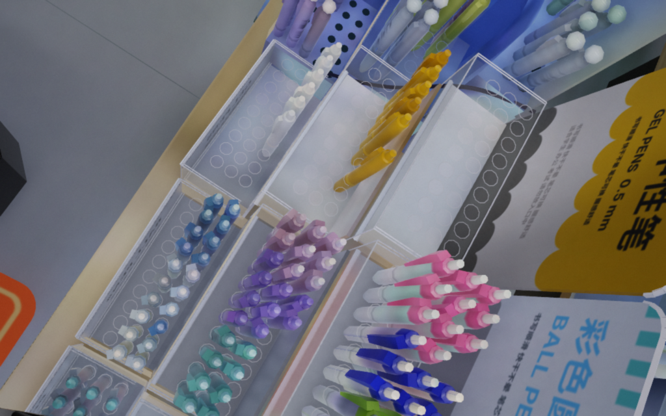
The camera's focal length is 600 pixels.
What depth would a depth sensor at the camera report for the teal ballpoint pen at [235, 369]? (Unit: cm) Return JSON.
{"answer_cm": 39.4}
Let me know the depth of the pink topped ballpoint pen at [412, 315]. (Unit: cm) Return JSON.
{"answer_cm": 34.0}
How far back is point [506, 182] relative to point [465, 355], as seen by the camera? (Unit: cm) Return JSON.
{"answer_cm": 8.6}
